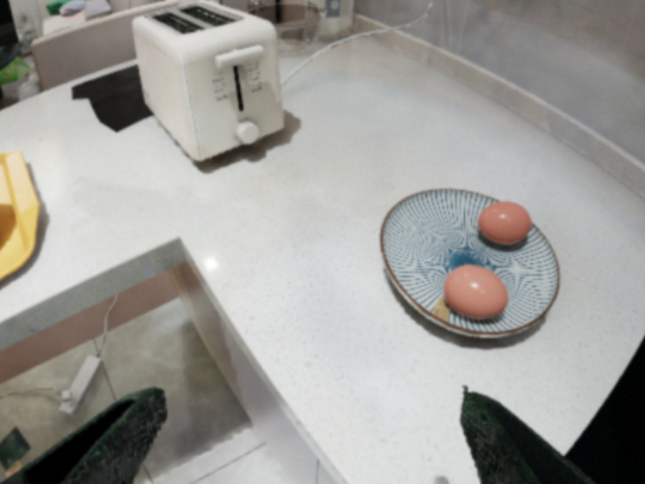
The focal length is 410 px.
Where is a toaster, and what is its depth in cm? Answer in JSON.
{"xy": [191, 94], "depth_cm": 40.9}
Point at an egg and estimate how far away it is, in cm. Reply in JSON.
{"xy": [463, 294], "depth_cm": 31.4}
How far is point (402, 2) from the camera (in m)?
0.76
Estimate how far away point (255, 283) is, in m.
0.37
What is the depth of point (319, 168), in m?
0.50
